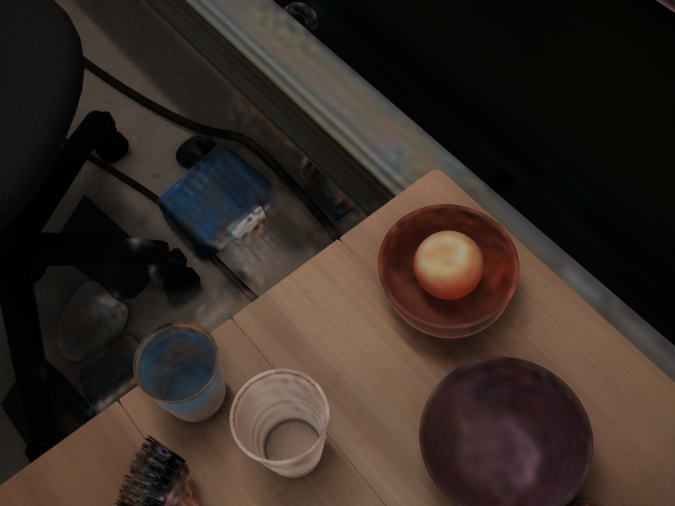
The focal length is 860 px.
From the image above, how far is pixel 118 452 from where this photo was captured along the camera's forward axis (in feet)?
2.849

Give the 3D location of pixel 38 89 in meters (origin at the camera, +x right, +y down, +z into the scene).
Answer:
(-0.361, -0.198, 1.037)

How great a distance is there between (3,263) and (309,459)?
778 millimetres

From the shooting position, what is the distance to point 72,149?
58.91 inches

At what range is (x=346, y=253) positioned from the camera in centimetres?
96.1

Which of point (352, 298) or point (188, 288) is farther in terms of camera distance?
point (188, 288)

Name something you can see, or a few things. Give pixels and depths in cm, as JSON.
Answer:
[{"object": "round fruit", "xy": [444, 274], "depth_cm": 86.1}, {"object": "grey rounded blob", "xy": [85, 309], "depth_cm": 144.5}, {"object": "dark brush", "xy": [155, 470], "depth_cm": 81.3}, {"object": "white cup", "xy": [293, 445], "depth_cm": 85.2}, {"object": "blue cup", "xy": [171, 374], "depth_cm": 89.0}, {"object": "purple bowl", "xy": [476, 414], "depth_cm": 84.4}]

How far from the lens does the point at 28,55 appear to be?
1.068 metres

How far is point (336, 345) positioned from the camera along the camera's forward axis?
0.907 m

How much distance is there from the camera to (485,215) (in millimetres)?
898

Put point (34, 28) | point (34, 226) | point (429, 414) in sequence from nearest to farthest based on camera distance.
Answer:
point (429, 414), point (34, 28), point (34, 226)

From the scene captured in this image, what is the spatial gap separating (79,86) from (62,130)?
72mm

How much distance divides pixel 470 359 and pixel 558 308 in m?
0.111

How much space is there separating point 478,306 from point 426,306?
55 millimetres

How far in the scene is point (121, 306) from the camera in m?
1.451

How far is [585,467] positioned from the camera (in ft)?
2.491

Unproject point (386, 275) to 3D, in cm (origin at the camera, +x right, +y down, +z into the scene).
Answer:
(5.2, 2.3, 90.8)

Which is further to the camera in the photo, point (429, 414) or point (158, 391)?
point (158, 391)
